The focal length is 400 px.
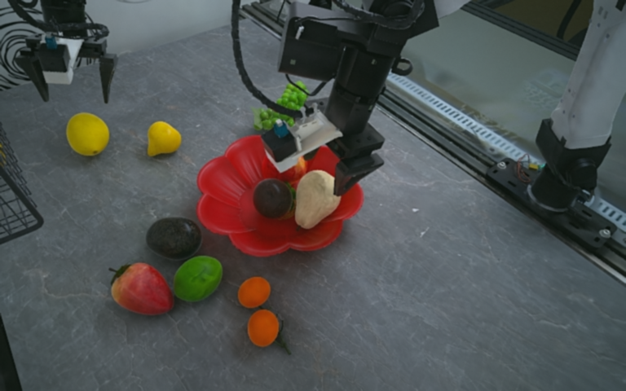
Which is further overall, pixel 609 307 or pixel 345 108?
pixel 609 307

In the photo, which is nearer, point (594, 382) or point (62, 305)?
point (594, 382)

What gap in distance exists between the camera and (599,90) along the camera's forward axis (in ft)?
1.55

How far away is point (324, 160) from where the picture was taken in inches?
26.52

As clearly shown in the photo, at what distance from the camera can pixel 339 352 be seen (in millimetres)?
496

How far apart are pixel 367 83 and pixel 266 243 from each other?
0.27 metres

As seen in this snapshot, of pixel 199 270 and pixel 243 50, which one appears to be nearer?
pixel 199 270

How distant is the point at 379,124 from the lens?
79.3 cm

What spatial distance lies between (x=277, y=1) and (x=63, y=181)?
781 mm

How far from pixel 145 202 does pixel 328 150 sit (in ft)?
1.02

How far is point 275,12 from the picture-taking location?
1.10 m

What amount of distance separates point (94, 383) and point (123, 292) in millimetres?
105

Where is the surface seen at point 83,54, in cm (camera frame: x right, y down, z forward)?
(-35.5, -21.9, 61.8)

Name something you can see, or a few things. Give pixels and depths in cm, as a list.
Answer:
- dark avocado (176, 239): 53.8 cm
- beige fake fruit (308, 195): 58.4 cm
- dark purple mangosteen (267, 204): 58.2 cm
- red strawberry (130, 286): 49.2 cm
- yellow lemon (92, 140): 67.4 cm
- green lime (200, 276): 50.9 cm

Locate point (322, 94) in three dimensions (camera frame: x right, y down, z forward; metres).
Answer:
(0.020, -0.216, 0.855)

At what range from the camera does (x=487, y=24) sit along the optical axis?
42.65 inches

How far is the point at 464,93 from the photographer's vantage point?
865mm

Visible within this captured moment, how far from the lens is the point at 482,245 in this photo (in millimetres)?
609
